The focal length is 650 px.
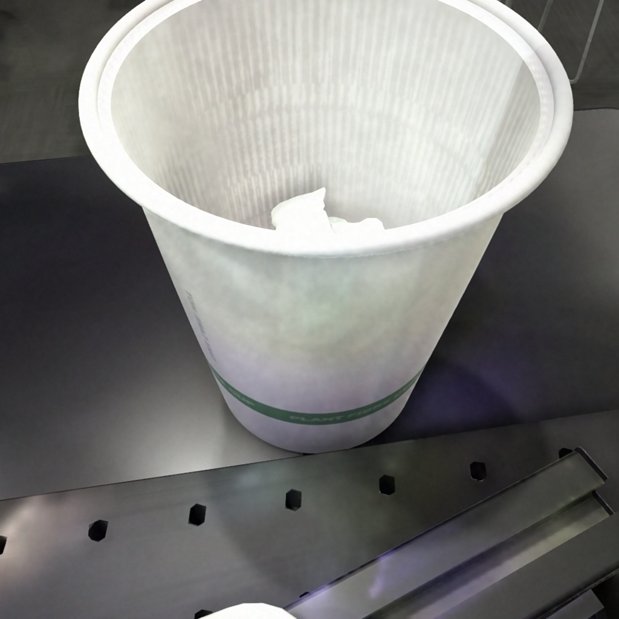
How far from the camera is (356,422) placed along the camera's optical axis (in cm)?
17.4

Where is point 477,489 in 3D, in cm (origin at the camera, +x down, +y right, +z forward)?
(4.8, 4.4, 17.2)

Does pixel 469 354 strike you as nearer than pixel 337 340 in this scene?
No

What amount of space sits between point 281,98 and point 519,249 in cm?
11.6

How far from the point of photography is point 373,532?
16.5 centimetres

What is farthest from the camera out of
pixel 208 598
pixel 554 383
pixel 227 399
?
pixel 554 383

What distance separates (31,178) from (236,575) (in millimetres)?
186

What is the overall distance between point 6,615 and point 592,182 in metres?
0.250

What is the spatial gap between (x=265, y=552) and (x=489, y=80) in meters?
0.124

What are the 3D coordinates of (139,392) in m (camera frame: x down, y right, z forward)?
(0.026, -0.054, 0.206)

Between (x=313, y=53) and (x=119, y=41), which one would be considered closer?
(x=119, y=41)

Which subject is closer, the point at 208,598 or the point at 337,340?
the point at 337,340

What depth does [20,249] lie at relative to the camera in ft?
0.792

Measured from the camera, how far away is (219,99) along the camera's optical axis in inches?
6.39

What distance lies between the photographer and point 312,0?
0.500 feet

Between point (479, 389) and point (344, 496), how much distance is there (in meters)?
0.062

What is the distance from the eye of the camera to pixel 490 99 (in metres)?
0.144

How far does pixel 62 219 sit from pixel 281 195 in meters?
0.104

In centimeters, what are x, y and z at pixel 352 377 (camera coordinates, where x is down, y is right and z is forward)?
(1.5, 1.0, 14.7)

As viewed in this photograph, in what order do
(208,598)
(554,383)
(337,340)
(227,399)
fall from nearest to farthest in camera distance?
(337,340), (208,598), (227,399), (554,383)

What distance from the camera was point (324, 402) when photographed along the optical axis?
158 millimetres

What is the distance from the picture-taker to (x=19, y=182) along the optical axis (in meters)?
0.263

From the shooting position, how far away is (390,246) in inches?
3.85
